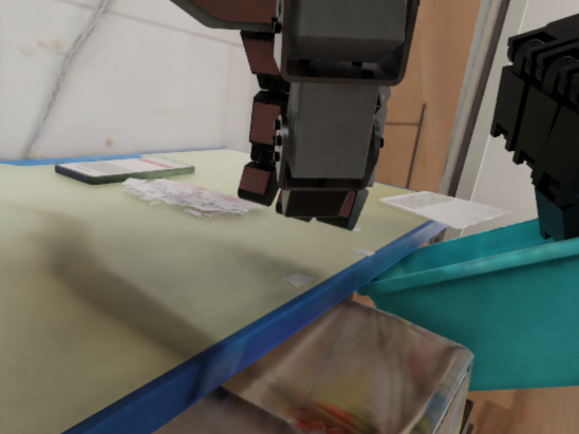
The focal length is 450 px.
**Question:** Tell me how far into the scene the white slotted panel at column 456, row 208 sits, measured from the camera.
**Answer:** 59.9cm

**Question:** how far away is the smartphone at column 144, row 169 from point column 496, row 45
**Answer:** 174.4cm

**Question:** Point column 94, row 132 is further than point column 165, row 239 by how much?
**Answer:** 26.9cm

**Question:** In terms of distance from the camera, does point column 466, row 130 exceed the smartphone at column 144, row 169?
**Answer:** Yes

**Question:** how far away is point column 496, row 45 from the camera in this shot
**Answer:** 182.1cm

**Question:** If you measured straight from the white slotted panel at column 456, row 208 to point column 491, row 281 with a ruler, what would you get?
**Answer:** 28.7cm

